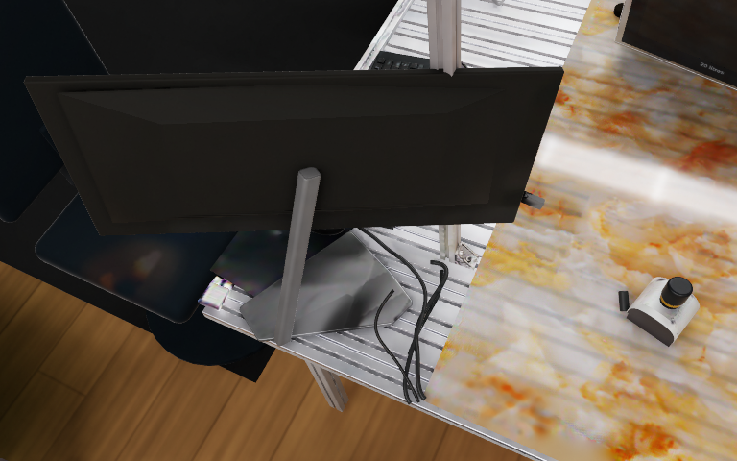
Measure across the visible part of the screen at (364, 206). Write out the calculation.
Real size ≈ 64.7 cm
Endpoints: (88, 212), (544, 203)
Size in pixels = √((544 − 88)² + (212 − 203)²) = 456 px
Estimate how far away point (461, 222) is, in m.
0.977
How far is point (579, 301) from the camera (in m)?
1.071
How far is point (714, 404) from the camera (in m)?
0.962
